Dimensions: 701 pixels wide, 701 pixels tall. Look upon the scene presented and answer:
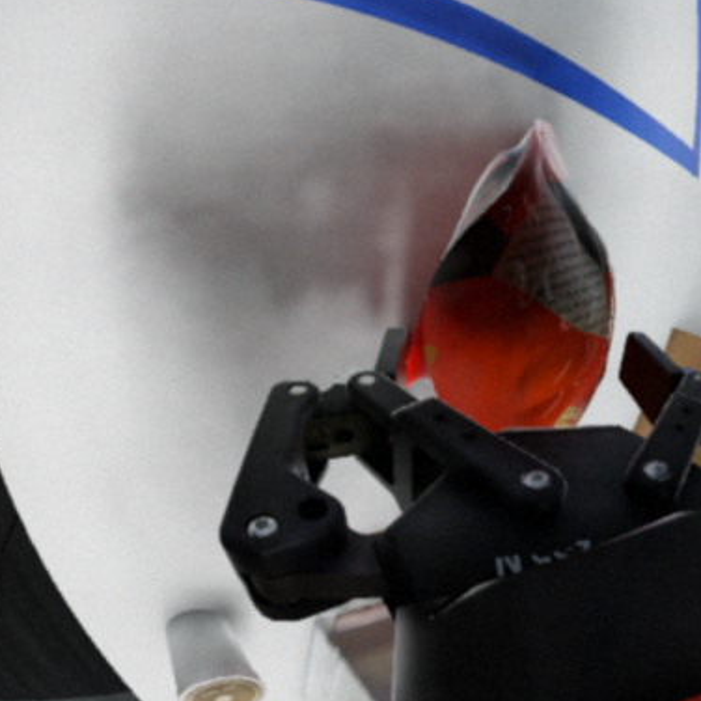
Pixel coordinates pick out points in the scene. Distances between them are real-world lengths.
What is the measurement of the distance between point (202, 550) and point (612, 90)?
1.160ft

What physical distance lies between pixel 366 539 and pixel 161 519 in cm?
13.0

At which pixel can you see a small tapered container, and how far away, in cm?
(217, 692), 15.5 cm

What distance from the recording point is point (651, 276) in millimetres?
294

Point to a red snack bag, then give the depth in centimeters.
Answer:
(487, 332), 14.3 centimeters

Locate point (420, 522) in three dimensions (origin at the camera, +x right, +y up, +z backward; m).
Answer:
(0.012, -0.032, -0.074)

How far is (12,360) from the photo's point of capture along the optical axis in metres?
0.12

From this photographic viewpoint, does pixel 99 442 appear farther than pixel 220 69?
Yes

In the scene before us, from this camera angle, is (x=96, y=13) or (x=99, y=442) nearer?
(x=96, y=13)

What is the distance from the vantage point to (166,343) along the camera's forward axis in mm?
147

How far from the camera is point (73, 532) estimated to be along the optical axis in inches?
5.90

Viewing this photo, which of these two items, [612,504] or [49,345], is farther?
[49,345]

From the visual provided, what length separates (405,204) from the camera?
0.17m

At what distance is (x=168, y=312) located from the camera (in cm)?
14.4

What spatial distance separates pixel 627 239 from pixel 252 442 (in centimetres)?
29.3

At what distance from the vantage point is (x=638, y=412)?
37.0 centimetres

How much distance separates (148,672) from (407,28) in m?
0.36

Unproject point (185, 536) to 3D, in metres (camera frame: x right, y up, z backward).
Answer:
(-0.078, -0.084, -0.176)

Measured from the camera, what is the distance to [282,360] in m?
0.17
